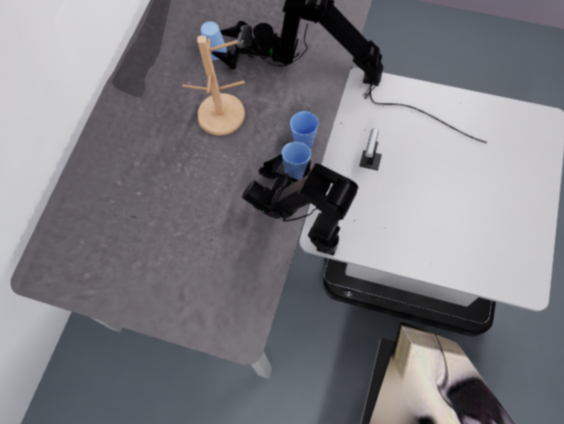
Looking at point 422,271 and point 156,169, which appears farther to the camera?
point 156,169

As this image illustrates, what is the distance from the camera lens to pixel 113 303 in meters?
1.544

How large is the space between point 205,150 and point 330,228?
565 millimetres

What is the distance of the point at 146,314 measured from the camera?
60.15 inches

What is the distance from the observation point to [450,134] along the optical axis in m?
1.720

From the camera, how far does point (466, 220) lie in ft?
5.260

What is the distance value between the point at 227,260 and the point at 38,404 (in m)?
1.206

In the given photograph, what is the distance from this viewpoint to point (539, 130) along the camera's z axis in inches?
67.43

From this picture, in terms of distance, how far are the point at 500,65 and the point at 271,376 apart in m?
1.904

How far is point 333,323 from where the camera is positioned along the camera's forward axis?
7.418ft

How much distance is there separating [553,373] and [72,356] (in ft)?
6.445

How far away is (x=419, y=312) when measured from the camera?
7.023 feet

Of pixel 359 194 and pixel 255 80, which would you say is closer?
pixel 359 194

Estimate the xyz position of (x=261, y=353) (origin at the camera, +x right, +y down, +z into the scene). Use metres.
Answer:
(-0.056, 0.386, 1.472)

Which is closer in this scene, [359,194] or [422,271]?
[422,271]

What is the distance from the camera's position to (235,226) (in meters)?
1.622

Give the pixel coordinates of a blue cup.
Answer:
(309,122)

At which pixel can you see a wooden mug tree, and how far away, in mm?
(225, 116), 1758 mm

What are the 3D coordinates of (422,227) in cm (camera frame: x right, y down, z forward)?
(41.8, 4.5, 160.1)
